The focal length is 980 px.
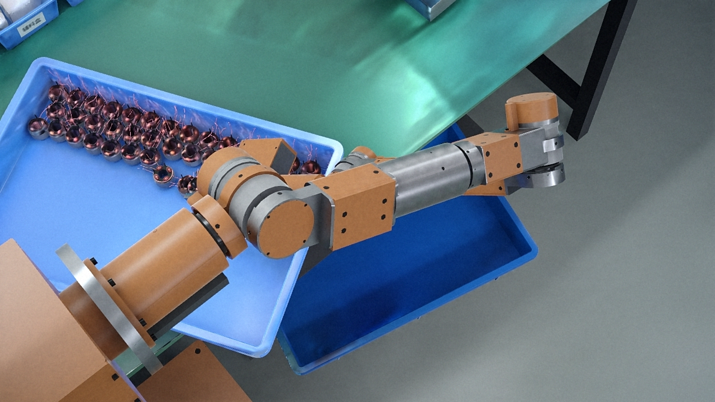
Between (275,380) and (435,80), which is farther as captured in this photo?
(275,380)

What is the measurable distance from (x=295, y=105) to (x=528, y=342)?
92.2 cm

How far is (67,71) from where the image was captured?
5.530 ft

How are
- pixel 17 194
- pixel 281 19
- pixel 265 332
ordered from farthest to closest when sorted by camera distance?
pixel 281 19, pixel 17 194, pixel 265 332

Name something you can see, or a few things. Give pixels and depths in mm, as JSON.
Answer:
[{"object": "copper coil", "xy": [77, 135], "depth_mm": 1706}]

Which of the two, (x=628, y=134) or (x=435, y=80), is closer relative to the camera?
(x=435, y=80)

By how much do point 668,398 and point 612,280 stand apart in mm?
304

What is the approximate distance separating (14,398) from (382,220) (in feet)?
1.402

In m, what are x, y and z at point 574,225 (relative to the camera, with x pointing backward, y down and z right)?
(-2.434, 0.060, 0.540)

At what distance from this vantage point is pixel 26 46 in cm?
180.1

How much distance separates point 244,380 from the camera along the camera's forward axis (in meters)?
2.286

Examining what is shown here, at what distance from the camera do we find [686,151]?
251.6 centimetres

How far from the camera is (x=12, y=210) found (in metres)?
1.653

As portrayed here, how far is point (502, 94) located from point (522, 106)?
140.9cm

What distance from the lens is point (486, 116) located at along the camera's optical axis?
8.449ft

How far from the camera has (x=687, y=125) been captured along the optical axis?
2548mm

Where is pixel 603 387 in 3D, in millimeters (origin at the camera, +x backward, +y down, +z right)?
(-2257, 431, 566)

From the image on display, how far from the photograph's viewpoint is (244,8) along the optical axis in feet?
5.987
